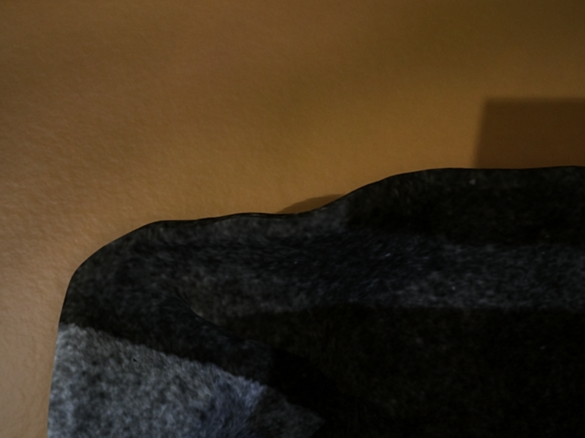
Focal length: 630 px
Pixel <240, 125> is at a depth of 17.3 cm.
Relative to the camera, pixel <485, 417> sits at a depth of 12.7 cm.
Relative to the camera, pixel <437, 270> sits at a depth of 11.5 cm.
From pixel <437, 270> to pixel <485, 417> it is 3.5 cm.
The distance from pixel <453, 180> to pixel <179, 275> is 5.0 cm.
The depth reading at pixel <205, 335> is 12.5 cm.
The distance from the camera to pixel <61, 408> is 10.3 cm.
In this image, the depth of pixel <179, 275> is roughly 11.3 cm.
